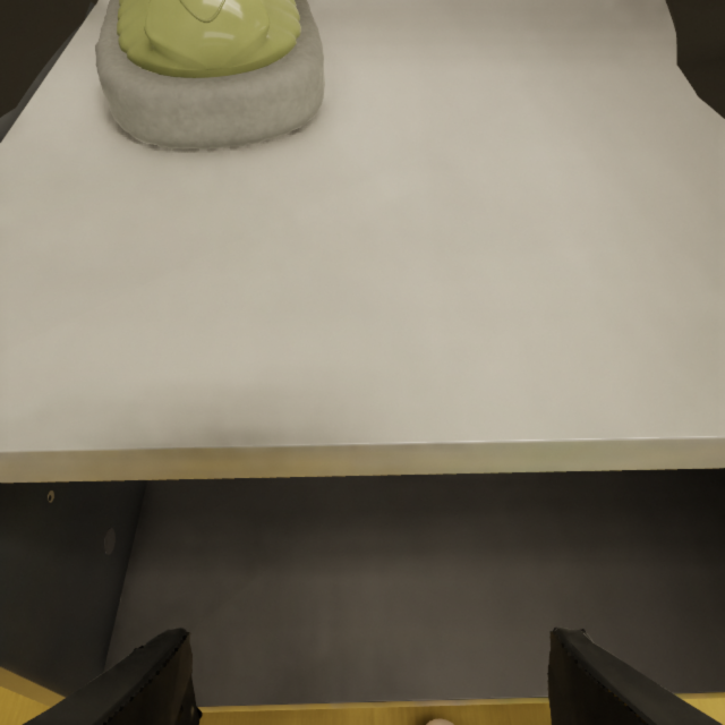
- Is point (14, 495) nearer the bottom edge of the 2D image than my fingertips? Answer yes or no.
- no
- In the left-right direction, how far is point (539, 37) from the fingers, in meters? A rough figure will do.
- right by 0.08 m
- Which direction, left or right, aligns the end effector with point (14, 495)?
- left
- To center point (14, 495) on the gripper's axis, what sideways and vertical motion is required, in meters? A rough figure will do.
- left by 0.12 m and down by 0.03 m
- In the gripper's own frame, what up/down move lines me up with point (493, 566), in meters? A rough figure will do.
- down by 0.11 m
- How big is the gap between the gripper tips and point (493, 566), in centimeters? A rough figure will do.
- 23 cm
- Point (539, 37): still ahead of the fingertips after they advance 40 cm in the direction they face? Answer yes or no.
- no
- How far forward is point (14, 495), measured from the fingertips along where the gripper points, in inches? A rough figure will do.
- 4 in
